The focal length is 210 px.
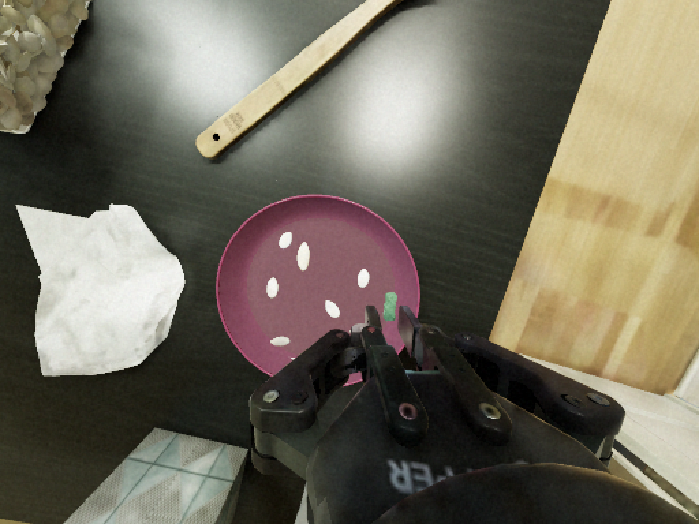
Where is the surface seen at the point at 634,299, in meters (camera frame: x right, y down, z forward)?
(1.280, 0.169, 0.940)

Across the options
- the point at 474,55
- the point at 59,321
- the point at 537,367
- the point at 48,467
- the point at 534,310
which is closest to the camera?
the point at 537,367

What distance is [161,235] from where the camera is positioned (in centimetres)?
20.3

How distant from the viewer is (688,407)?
3.110 ft

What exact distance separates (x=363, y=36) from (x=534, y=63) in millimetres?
145

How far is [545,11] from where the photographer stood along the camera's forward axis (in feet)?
0.556

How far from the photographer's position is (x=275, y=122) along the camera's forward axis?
18.5cm

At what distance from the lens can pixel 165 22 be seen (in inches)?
6.79

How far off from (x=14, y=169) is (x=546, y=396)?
424 mm

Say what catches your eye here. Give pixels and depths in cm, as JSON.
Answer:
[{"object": "brown wooden spoon", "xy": [290, 75], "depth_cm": 17.2}, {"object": "white napkin", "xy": [118, 296], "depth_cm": 20.7}]

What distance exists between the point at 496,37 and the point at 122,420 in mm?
537

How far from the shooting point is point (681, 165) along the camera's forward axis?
840 mm

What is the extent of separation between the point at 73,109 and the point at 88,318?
193 millimetres

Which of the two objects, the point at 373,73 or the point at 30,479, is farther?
the point at 30,479

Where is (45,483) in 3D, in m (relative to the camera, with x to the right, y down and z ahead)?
(-0.375, 0.274, 0.258)

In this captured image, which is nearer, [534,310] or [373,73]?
[373,73]

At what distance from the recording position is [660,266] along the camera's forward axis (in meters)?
0.913

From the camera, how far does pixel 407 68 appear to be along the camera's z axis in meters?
0.177
